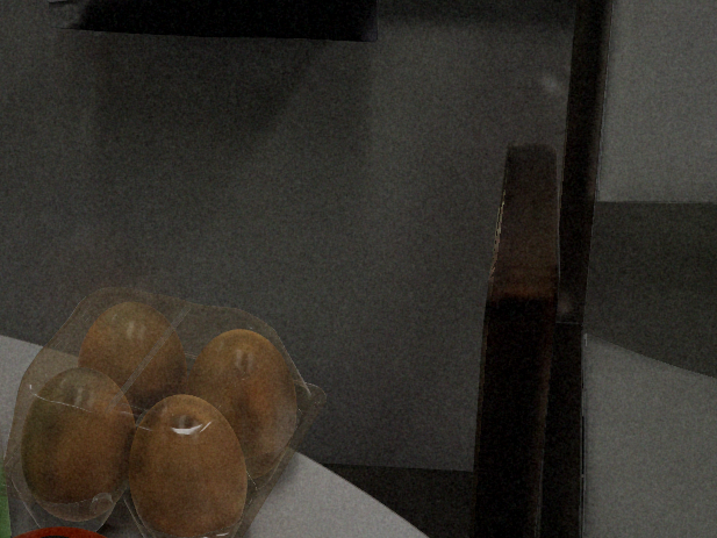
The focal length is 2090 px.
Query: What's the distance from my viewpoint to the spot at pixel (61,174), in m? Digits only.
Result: 1.68
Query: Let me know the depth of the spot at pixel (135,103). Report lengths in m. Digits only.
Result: 1.64
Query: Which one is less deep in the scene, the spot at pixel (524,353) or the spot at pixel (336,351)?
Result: spot at pixel (524,353)
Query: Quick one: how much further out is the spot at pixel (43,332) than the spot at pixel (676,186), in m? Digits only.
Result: 0.29
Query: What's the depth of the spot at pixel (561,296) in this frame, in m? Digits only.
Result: 1.51
